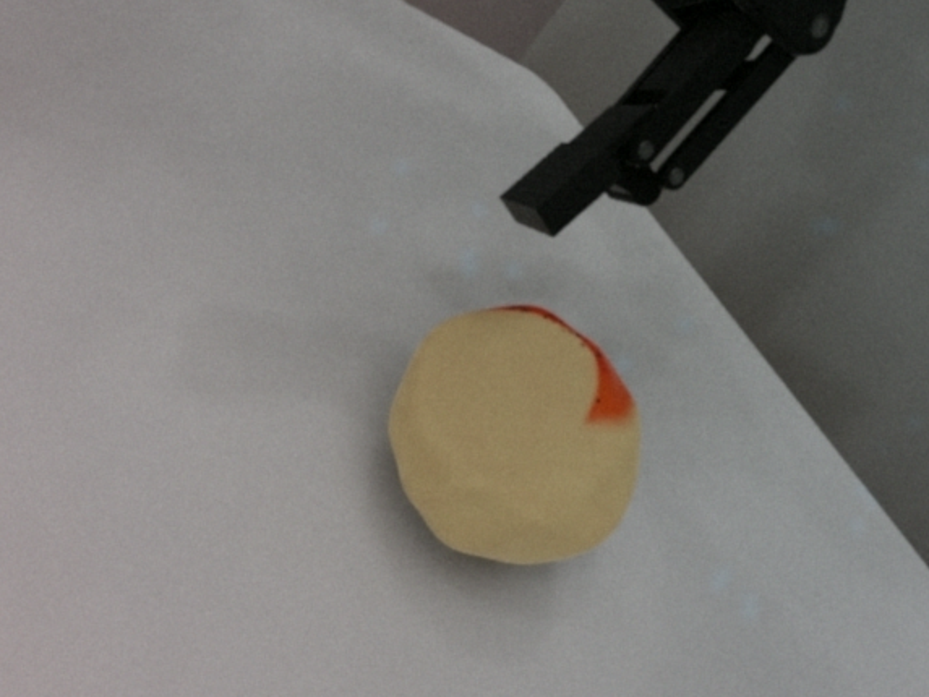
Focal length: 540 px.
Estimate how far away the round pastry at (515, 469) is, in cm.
11.5
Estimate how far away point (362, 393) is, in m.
0.14
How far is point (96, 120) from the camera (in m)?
0.15
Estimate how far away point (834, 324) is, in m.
0.43
